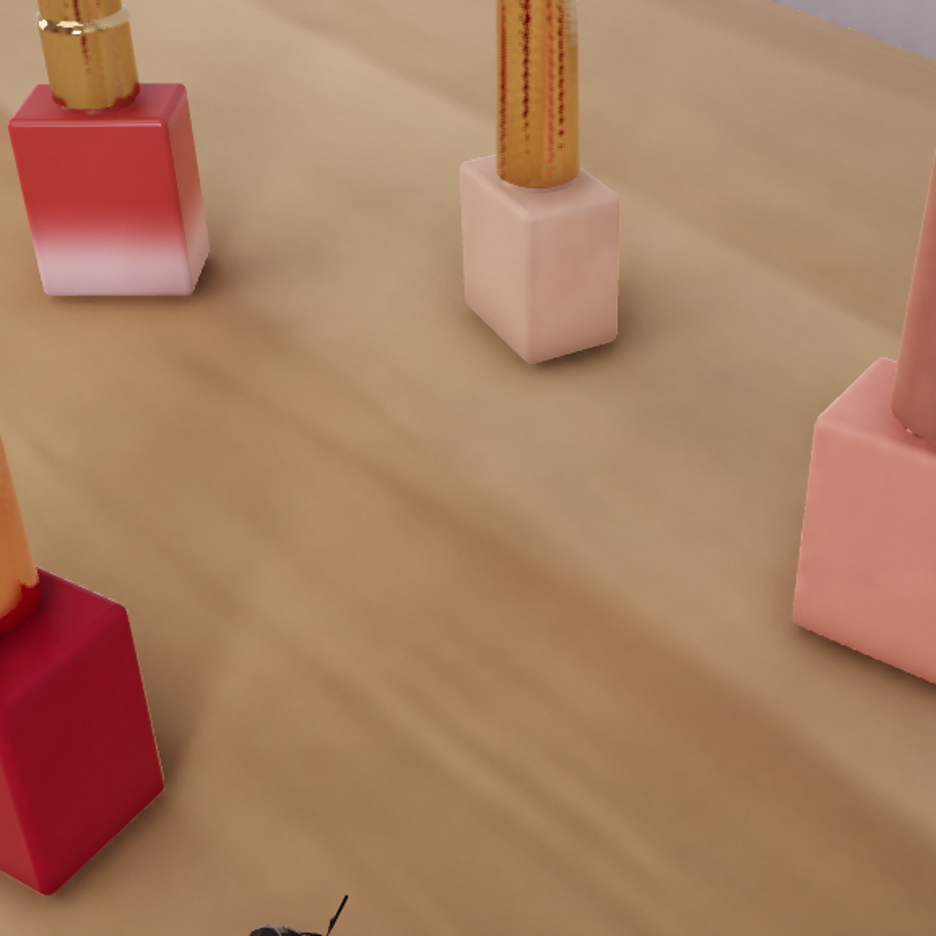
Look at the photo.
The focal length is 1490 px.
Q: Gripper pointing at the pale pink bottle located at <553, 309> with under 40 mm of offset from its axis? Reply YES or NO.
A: YES
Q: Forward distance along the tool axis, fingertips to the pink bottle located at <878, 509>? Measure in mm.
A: 120
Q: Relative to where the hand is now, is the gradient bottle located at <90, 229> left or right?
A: left
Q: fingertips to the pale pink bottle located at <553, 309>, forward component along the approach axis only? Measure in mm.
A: 201
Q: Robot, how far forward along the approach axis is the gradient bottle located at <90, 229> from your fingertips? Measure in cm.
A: 21.6
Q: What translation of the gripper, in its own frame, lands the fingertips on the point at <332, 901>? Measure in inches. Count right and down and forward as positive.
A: (-1.6, 2.1, 2.9)
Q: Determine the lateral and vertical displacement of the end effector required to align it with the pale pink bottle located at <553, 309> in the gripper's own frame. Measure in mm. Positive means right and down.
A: (-25, 16)
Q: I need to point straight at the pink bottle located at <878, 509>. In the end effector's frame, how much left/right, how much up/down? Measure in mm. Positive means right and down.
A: (29, 18)
